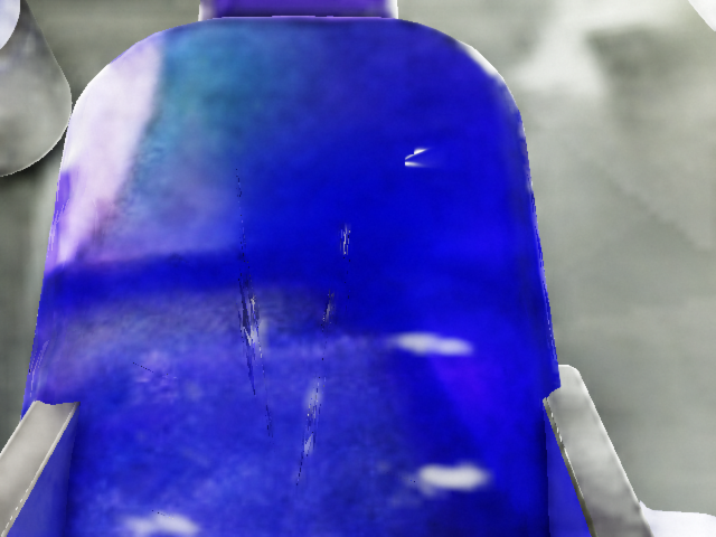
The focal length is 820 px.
So how far away from us is point (107, 149) in this picture? Write numbers in words.
five inches

Assess if point (614, 280) is at a larger distance from the camera than point (414, 297). (yes/no)
yes

How far from the camera would you say point (188, 476) is? Write numbers in words.
four inches

Depth of point (243, 203) from the viewer? Write numbers in words.
four inches

Quick sanity check: point (709, 142) more than 10 inches out from the camera? (yes/no)
no

distance from camera to point (46, 162)? Write numbers in words.
seven inches

